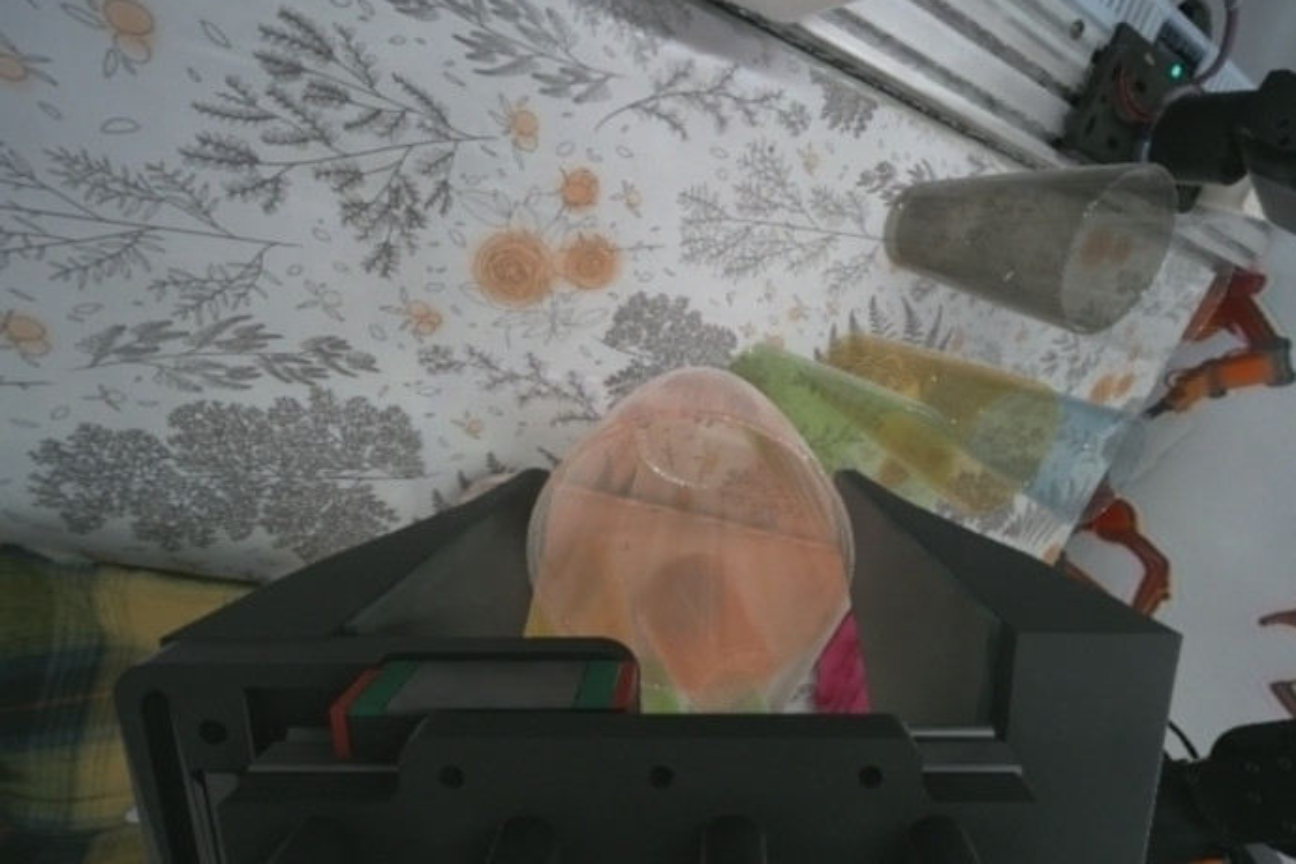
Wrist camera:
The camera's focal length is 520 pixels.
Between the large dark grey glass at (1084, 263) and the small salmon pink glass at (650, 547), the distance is 31.1cm.
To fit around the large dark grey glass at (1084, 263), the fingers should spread 8.2cm.
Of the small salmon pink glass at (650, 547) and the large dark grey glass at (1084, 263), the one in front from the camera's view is the small salmon pink glass.
